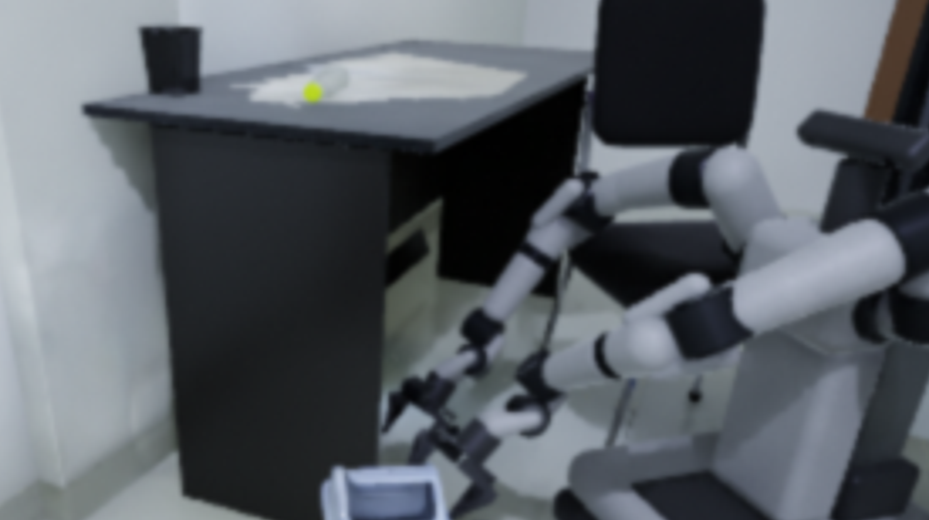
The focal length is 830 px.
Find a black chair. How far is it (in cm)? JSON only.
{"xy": [680, 75], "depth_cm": 157.7}
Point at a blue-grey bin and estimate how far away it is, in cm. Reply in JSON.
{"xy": [383, 511], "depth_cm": 121.3}
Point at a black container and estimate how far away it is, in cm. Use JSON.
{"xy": [170, 48], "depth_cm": 133.5}
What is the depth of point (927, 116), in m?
1.025
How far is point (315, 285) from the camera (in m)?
1.274
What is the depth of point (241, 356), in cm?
139.1
